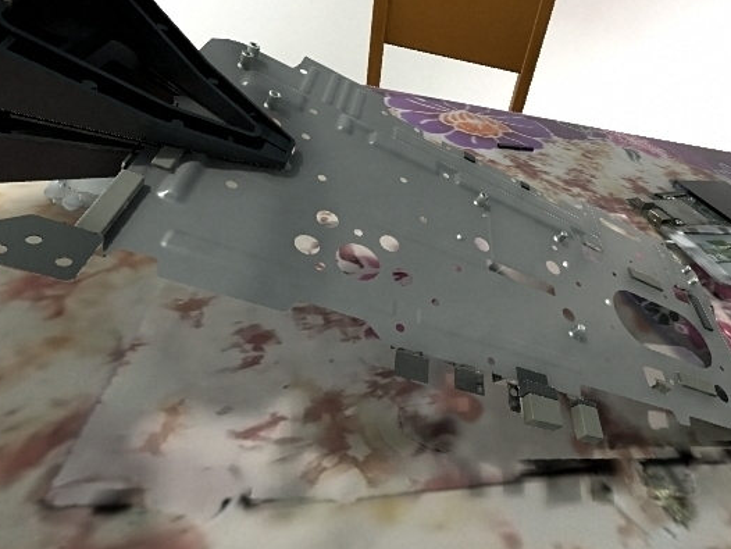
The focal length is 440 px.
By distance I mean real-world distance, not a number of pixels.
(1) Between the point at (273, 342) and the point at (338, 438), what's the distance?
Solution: ~0.055 metres
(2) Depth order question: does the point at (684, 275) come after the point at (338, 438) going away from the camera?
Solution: Yes
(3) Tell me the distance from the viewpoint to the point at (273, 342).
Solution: ~0.209 metres
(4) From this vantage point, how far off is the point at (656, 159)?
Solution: ~0.453 metres
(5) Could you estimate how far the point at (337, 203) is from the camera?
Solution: ~0.154 metres
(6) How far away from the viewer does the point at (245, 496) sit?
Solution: ~0.159 metres
